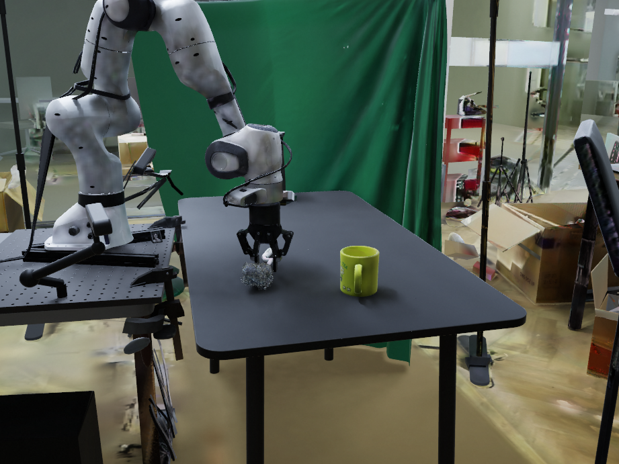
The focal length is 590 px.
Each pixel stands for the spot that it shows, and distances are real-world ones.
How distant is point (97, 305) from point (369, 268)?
60.4 centimetres

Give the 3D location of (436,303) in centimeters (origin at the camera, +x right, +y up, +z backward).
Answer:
(27.6, -15.6, -127.7)

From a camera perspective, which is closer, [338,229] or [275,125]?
[338,229]

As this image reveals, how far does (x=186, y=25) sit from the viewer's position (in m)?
1.275

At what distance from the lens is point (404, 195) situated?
2.352 metres

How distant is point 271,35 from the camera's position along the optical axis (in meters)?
2.279

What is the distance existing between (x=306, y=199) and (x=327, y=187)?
0.618 feet

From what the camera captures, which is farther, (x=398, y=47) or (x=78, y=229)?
(x=398, y=47)

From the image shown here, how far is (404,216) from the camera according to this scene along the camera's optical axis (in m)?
2.291

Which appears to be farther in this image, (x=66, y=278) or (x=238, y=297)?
(x=66, y=278)

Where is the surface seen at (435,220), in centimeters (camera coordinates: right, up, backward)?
(47.6, 4.3, -222.2)

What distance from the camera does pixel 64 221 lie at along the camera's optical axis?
4.973ft

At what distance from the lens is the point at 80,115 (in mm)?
1413

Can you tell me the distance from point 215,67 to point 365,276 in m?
0.578

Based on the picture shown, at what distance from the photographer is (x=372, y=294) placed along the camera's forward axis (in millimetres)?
1322

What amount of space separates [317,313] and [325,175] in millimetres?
1247

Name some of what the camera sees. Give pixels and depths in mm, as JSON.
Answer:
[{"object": "yellow-green mug", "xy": [357, 259], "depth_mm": 1284}, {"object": "scrubber brush", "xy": [250, 272], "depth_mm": 1318}]

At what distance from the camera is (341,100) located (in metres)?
2.276
